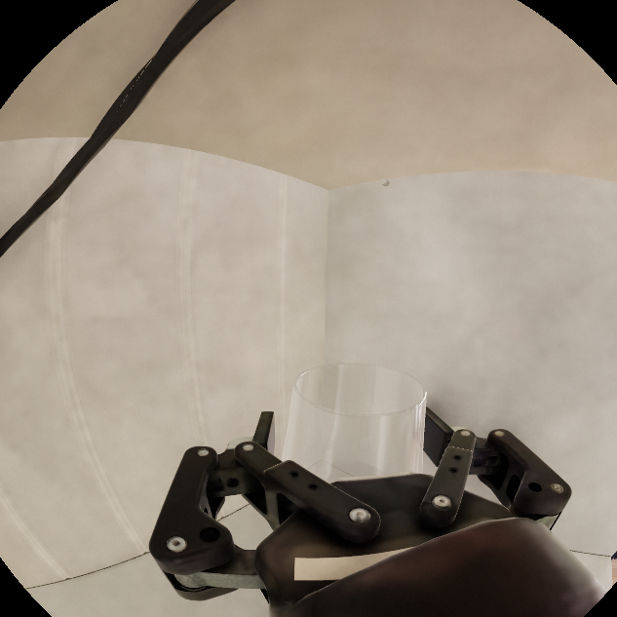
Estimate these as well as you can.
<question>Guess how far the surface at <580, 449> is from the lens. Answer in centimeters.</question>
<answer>7.9 cm or so.</answer>
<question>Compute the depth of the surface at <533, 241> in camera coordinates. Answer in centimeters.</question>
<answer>10.4 cm, roughly.</answer>
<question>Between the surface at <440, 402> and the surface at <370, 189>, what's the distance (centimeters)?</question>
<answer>Estimated: 14.9 cm.</answer>
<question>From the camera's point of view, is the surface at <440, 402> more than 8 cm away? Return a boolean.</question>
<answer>True</answer>
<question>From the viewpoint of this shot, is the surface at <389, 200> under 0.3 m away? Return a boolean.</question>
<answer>True</answer>
